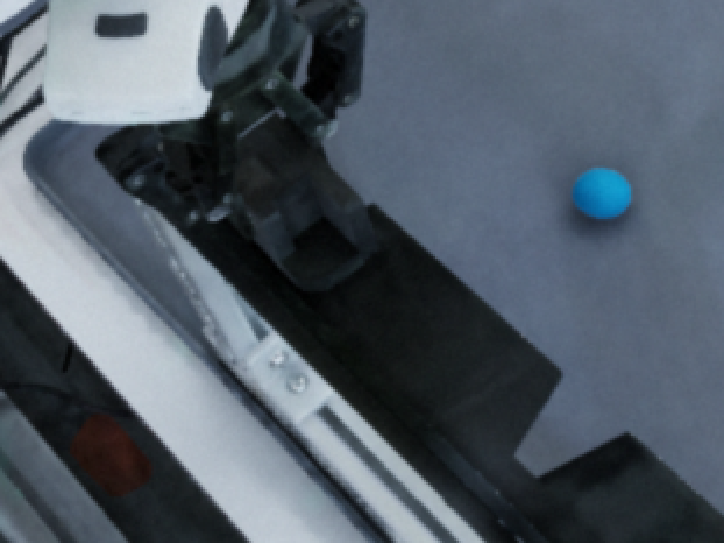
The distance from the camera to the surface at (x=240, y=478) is 116 cm.
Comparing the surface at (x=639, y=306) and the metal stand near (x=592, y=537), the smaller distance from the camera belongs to the metal stand near (x=592, y=537).
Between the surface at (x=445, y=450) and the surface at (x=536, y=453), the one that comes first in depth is the surface at (x=445, y=450).
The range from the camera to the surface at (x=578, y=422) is 113 cm.
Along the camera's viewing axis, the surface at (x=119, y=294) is 125 cm out.
